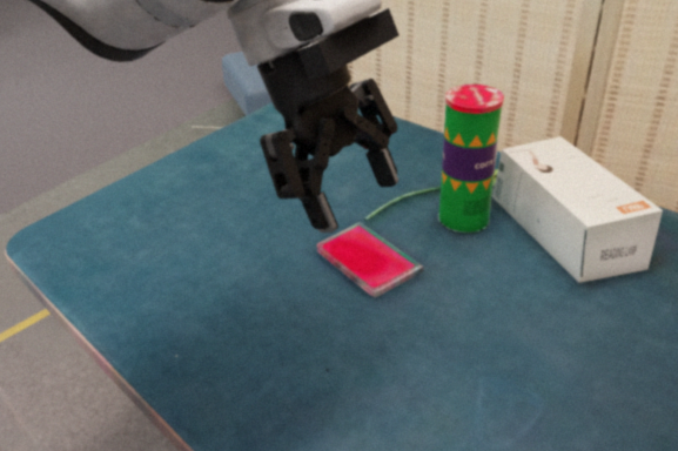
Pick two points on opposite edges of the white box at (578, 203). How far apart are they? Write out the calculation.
True span ≈ 13.8 cm
Edge pixels: (545, 250), (604, 168)
Span in pixels = √((604 − 545)² + (250 − 168)²) = 101 px
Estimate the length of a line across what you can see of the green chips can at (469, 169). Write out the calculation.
True span ≈ 6.9 cm
Edge pixels: (442, 168), (494, 171)
Span in pixels = √((494 − 442)² + (171 − 168)²) = 52 px
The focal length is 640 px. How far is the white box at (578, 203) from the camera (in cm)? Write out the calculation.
Distance = focal length × true span ÷ span in pixels = 640 × 13.8 ÷ 101 = 87.4 cm
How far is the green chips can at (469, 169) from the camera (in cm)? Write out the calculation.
Distance = focal length × true span ÷ span in pixels = 640 × 6.9 ÷ 52 = 84.9 cm
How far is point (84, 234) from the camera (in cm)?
101.9
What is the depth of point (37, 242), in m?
1.012
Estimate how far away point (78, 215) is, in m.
1.067
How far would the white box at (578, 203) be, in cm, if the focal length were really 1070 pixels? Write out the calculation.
Distance = focal length × true span ÷ span in pixels = 1070 × 13.8 ÷ 101 = 146.2 cm
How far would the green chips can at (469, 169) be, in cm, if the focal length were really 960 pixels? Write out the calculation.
Distance = focal length × true span ÷ span in pixels = 960 × 6.9 ÷ 52 = 127.4 cm
